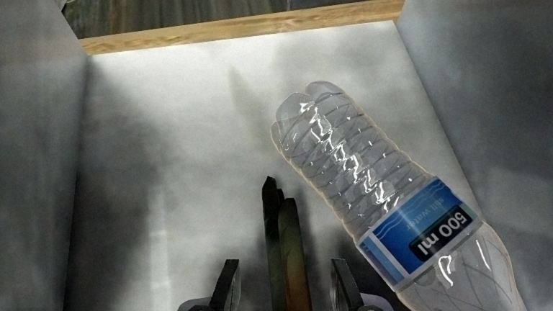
Tell me whether the clear plastic bottle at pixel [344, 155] sits left of the fingers. Return JSON.
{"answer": false}

How big a vertical shift, in the tool frame, aims the gripper at the clear plastic bottle in mm? Return JSON. Count up as positive.
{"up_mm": 49}

Report the horizontal and vertical correction that brings the gripper in line with pixel [106, 309]. Use mm. Return JSON. Use signs: + is right and up.
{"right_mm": -110, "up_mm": -47}

Is the target, pixel [60, 237], left or right of where the fingers are? Return JSON.
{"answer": "left"}

